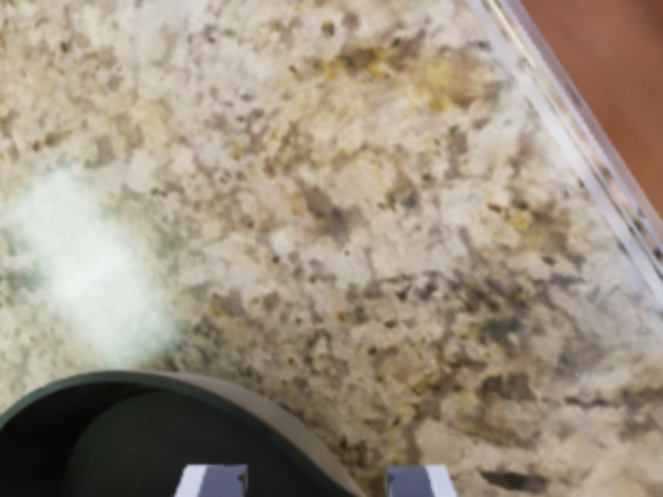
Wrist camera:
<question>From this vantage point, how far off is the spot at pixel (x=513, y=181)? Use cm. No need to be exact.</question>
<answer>19</answer>
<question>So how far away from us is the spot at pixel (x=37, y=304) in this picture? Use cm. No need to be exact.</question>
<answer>25</answer>
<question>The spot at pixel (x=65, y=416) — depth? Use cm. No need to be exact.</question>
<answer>24</answer>
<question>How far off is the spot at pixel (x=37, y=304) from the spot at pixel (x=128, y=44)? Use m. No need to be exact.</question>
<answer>0.10</answer>
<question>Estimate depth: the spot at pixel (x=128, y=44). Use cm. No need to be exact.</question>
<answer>22</answer>
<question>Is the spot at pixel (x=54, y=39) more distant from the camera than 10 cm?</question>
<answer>yes</answer>
